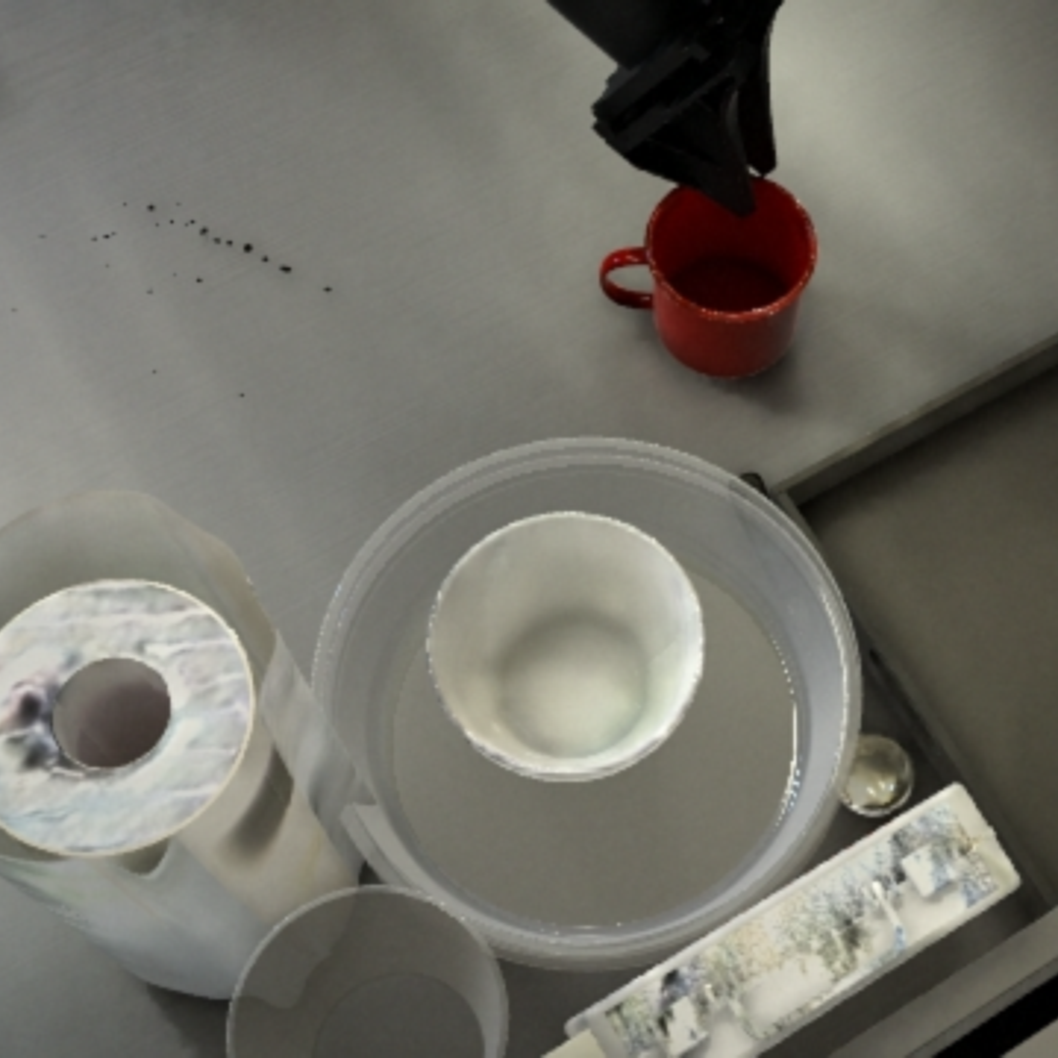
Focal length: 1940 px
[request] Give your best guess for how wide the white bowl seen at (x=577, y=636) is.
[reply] 13.1 centimetres
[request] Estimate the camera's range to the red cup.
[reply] 109.7 centimetres
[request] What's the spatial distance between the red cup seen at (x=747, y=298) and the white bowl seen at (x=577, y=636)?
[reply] 23.3 centimetres
